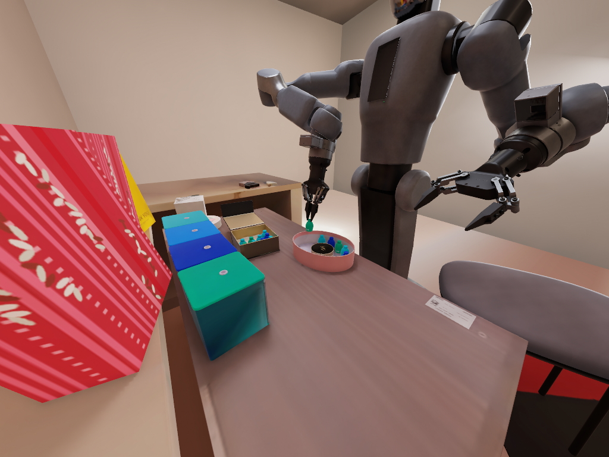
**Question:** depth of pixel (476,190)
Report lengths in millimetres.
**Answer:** 342

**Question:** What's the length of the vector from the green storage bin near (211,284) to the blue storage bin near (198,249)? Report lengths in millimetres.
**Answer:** 144

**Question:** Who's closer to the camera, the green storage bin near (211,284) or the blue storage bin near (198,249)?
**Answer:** green storage bin

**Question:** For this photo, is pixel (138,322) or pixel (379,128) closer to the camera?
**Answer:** pixel (138,322)

